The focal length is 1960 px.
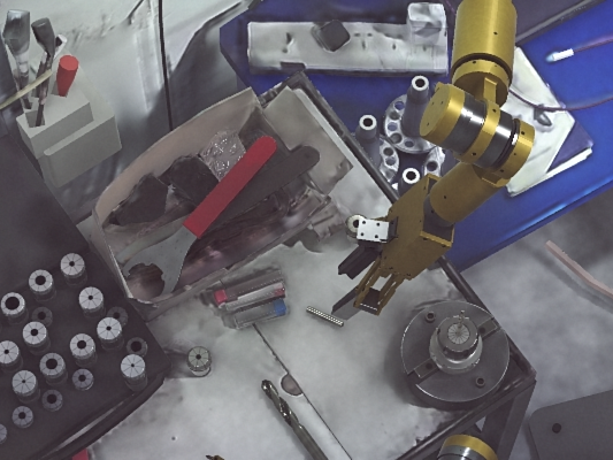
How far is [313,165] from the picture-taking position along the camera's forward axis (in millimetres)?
2446

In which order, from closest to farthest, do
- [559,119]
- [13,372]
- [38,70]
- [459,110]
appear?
[459,110] → [13,372] → [38,70] → [559,119]

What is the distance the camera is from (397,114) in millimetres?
2890

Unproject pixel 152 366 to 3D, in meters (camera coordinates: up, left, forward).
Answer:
(-0.166, 0.187, 2.383)

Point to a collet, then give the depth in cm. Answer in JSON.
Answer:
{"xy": [106, 326], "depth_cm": 235.0}

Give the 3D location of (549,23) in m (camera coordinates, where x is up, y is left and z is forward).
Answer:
(0.309, -0.363, 2.937)

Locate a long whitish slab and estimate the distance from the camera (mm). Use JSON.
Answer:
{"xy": [399, 48], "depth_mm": 2919}

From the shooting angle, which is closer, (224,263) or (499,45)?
(499,45)

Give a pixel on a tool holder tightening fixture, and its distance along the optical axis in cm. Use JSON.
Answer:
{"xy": [467, 390], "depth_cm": 236.4}

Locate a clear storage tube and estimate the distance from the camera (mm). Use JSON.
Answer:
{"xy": [281, 307], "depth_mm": 2424}

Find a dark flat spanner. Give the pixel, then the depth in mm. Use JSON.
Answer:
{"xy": [243, 200], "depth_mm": 2448}

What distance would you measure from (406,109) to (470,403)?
60.3 cm

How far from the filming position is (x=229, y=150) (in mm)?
2489

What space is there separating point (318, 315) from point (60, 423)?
0.344 m

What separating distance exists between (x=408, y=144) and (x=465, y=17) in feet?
2.559

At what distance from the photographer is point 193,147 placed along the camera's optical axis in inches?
97.34

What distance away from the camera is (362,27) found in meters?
2.937

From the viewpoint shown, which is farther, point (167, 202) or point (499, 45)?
point (167, 202)

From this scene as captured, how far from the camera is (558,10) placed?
2.945 meters

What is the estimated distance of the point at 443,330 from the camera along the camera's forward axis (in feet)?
7.638

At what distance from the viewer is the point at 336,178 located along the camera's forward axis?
96.30 inches

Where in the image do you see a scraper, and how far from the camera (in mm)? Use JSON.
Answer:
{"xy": [14, 36], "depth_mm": 2471}

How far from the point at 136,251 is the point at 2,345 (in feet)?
0.716
